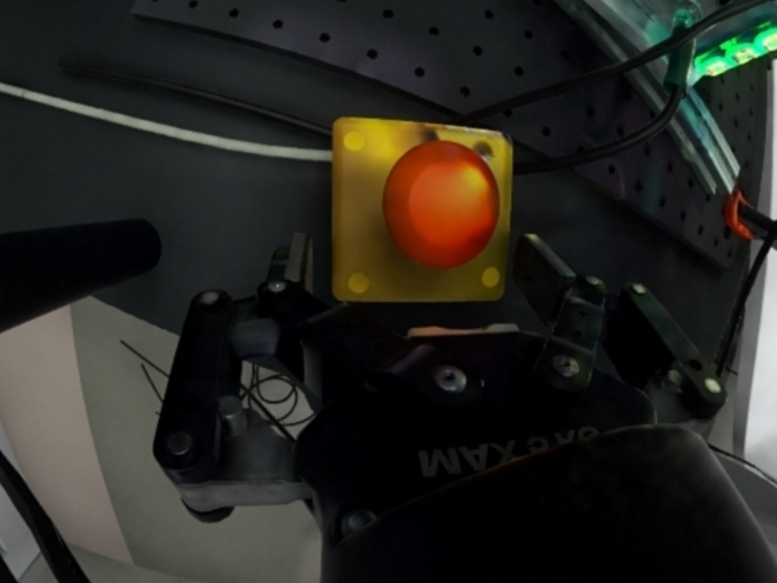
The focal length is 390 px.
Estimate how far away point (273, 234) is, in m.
0.200
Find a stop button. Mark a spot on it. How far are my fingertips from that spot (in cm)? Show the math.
Where the fingertips would meet: pixel (413, 239), depth ≈ 16.7 cm
Stop button: pixel (456, 207), depth ≈ 11.0 cm
Forward = object depth - fingertip depth = 11.0 - 16.7 = -5.7 cm
Right of the fingertips ≈ 0.2 cm
Down from the fingertips ≈ -0.9 cm
Straight-line distance = √(forward² + right² + down²) = √((-5.7)² + 0.2² + (-0.9)²) = 5.8 cm
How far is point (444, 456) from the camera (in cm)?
6.1
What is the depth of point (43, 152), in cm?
19.2
